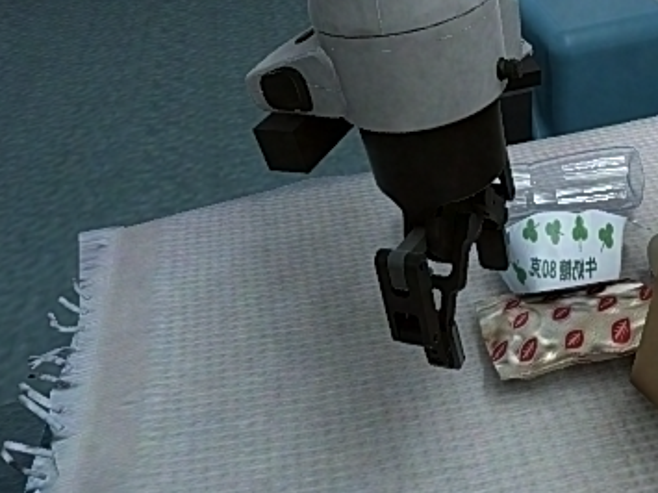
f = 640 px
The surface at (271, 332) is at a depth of 0.590m.
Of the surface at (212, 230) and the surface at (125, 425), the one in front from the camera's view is the surface at (125, 425).
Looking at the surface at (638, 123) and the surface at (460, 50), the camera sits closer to the surface at (460, 50).
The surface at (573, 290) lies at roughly 0.519m from the camera.
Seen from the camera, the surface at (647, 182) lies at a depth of 0.613m.
